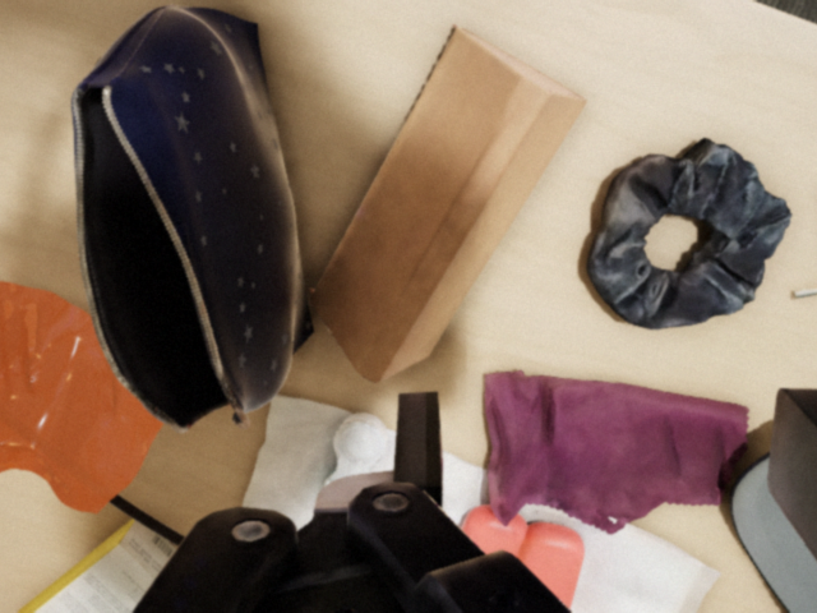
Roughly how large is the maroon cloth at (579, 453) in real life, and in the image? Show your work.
Real size: about 13.4 cm
Edge pixels: (492, 446), (735, 466)
Apparent size = sqrt((735 - 492)^2 + (466 - 446)^2) = 244 px
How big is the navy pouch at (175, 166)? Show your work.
Real size: about 19.4 cm
Edge pixels: (151, 9), (214, 411)
Apparent size = sqrt((214 - 151)^2 + (411 - 9)^2) = 407 px
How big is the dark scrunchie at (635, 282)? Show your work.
Real size: about 9.7 cm
Edge pixels: (642, 327), (727, 145)
Apparent size = sqrt((727 - 642)^2 + (327 - 145)^2) = 201 px
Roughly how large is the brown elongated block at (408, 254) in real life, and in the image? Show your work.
Real size: about 16.3 cm
Edge pixels: (348, 360), (521, 61)
Apparent size = sqrt((521 - 348)^2 + (360 - 61)^2) = 345 px
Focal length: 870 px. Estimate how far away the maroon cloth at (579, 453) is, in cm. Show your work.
Distance from the camera = focal length * real size / apparent size = 870 * 13.4 / 244 = 47.8 cm
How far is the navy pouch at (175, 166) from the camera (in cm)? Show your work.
Distance from the camera = focal length * real size / apparent size = 870 * 19.4 / 407 = 41.5 cm
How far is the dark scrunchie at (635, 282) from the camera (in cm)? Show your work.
Distance from the camera = focal length * real size / apparent size = 870 * 9.7 / 201 = 42.0 cm
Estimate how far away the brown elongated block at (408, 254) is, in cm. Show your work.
Distance from the camera = focal length * real size / apparent size = 870 * 16.3 / 345 = 41.1 cm
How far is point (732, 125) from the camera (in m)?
0.421
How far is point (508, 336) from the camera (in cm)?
47.3
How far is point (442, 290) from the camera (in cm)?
41.5
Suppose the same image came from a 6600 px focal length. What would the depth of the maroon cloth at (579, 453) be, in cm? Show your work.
Distance from the camera = focal length * real size / apparent size = 6600 * 13.4 / 244 = 362.5 cm
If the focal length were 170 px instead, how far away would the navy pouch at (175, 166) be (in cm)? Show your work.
Distance from the camera = focal length * real size / apparent size = 170 * 19.4 / 407 = 8.1 cm
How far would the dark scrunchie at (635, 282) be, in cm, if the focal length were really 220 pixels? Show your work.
Distance from the camera = focal length * real size / apparent size = 220 * 9.7 / 201 = 10.6 cm
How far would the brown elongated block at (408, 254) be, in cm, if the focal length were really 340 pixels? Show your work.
Distance from the camera = focal length * real size / apparent size = 340 * 16.3 / 345 = 16.1 cm
